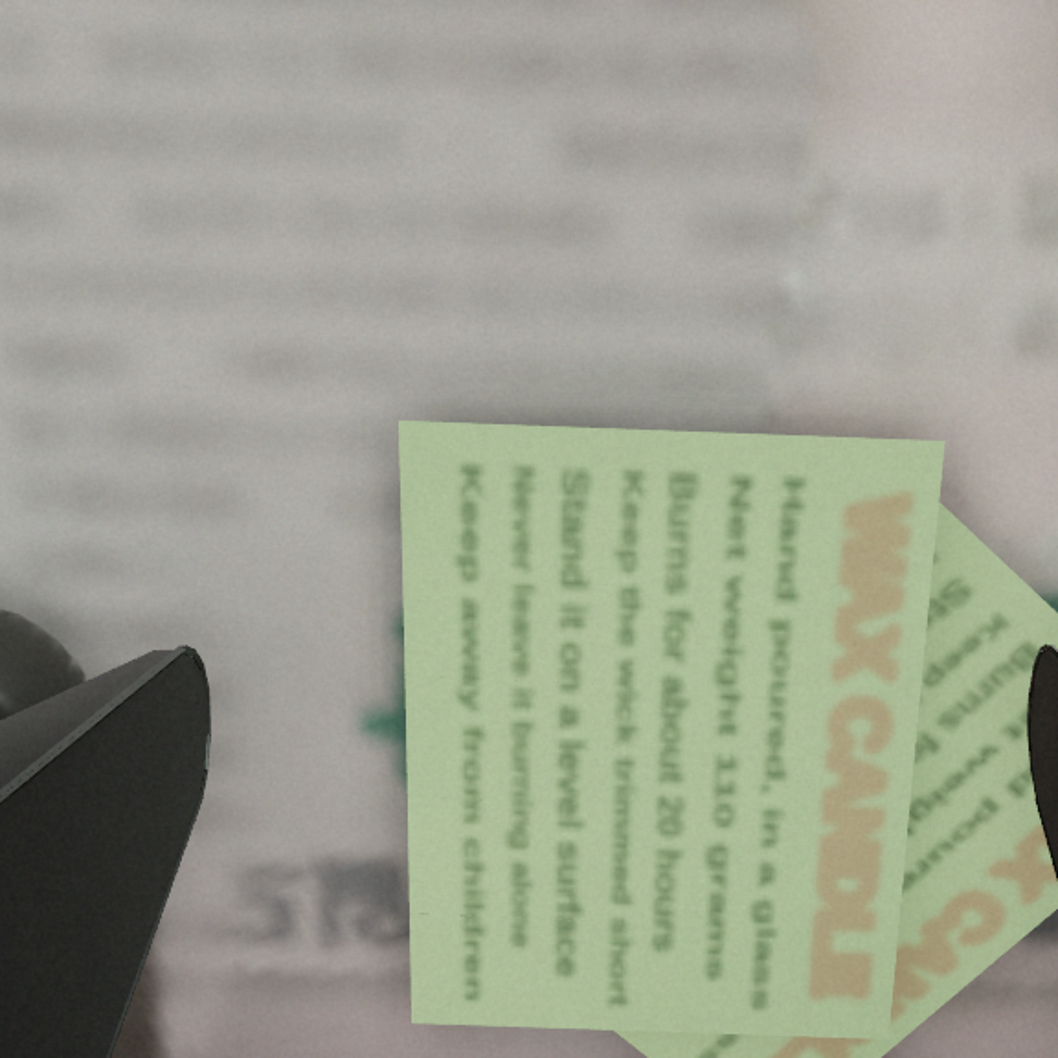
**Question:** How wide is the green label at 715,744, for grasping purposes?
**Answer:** 0.032m

